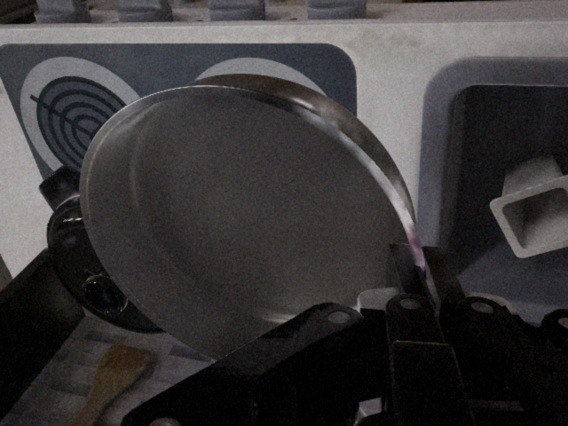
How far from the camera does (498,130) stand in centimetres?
36.8

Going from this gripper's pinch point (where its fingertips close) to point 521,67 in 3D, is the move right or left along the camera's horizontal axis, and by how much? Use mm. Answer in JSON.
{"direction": "right", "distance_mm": 82}

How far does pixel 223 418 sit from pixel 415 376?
34mm

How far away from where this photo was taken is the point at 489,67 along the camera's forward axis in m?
0.277

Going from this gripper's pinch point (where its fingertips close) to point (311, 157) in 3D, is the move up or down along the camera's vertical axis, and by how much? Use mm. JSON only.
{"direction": "up", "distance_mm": 38}

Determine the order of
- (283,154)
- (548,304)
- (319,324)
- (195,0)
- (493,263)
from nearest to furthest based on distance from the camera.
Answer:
(319,324) < (283,154) < (548,304) < (493,263) < (195,0)

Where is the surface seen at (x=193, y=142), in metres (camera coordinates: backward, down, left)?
(-0.184, -0.025, 0.032)

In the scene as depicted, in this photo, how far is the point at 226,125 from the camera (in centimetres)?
17.6

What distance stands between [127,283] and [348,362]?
0.116m

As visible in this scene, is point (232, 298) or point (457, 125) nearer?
point (232, 298)

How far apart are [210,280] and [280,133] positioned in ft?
0.270

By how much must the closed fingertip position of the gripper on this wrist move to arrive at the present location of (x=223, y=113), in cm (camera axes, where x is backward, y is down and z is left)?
(-0.3, -5.3, 6.1)

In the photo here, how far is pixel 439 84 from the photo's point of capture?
0.290 meters

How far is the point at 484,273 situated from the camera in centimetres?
38.5

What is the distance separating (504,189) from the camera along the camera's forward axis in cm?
35.4

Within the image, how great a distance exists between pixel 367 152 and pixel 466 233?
303 mm

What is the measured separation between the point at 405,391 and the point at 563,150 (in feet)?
1.090

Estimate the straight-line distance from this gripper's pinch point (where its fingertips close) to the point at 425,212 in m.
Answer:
0.178

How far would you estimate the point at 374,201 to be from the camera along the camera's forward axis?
0.174 meters

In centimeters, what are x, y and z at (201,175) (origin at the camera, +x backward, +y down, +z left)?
(-19.2, -1.4, 3.0)

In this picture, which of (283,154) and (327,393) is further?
(283,154)

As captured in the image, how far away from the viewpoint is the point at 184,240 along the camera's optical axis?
0.216 m

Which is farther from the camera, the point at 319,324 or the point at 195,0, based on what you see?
the point at 195,0

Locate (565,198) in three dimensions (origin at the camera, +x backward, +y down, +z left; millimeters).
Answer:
(-365, -10, -195)

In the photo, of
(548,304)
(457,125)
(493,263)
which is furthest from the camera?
(493,263)

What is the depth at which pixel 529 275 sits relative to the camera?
37.8 centimetres

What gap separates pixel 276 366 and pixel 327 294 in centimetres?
10.8
